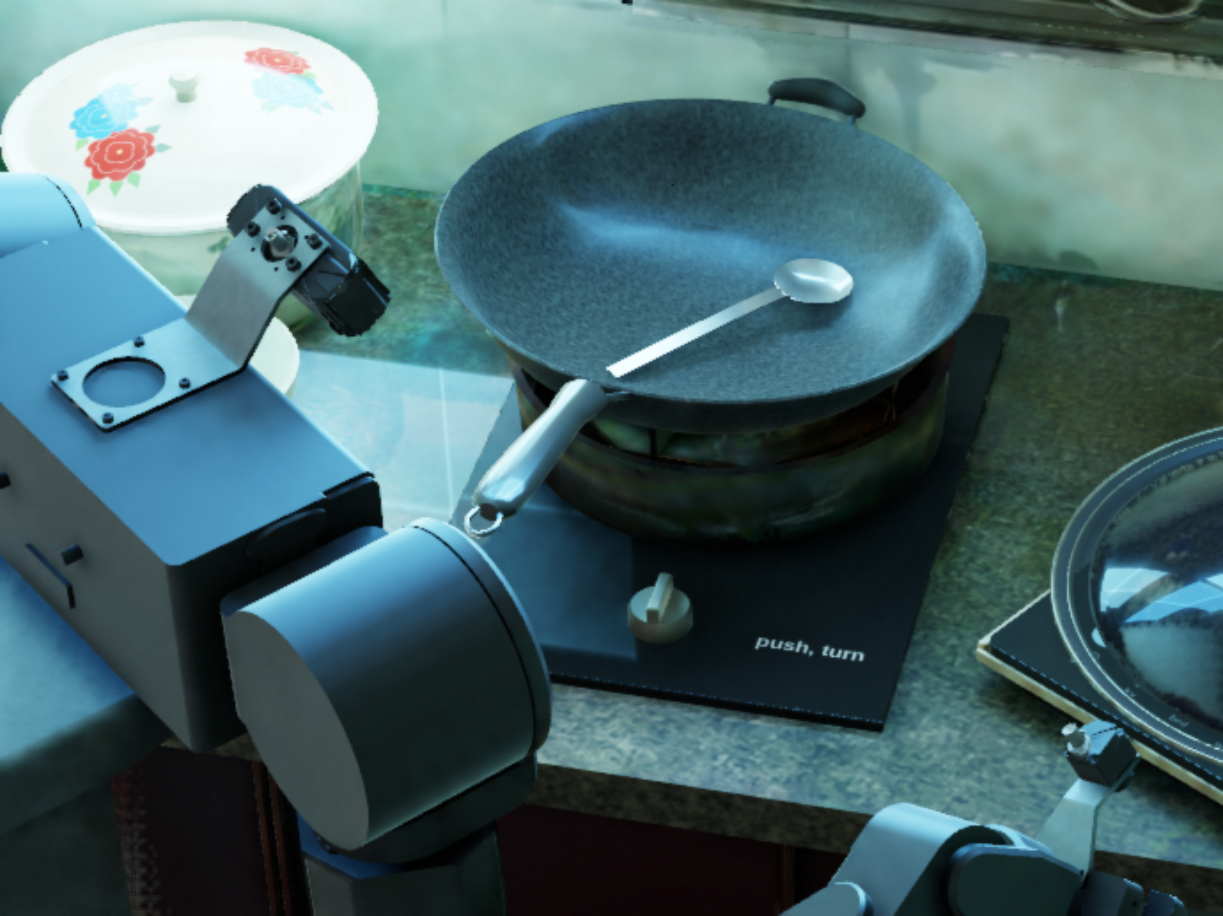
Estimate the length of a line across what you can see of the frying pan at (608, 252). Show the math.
Physical size ~ 33.9 cm
Opposite edges: (491, 337), (944, 179)
Apparent size = sqrt((944 - 491)**2 + (337 - 179)**2) = 480 px
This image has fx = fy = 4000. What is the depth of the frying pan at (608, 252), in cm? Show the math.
Distance from the camera = focal length * physical size / apparent size = 4000 * 33.9 / 480 = 282.5 cm
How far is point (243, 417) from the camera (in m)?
1.89
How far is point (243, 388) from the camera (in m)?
1.91
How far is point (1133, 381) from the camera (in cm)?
280.4
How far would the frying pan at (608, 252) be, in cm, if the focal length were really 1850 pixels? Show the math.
Distance from the camera = focal length * physical size / apparent size = 1850 * 33.9 / 480 = 130.7 cm
